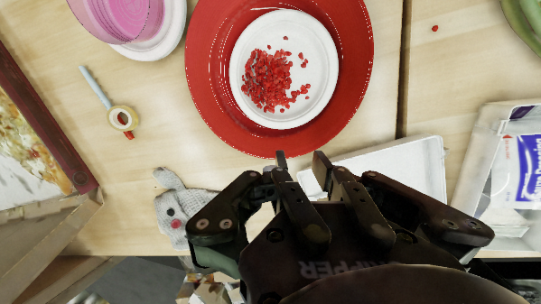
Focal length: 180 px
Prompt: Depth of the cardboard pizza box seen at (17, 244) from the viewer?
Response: ~14.5 in

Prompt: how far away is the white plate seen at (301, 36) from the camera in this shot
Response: ~9.7 in

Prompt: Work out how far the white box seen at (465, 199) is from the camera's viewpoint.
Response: ~11.1 in

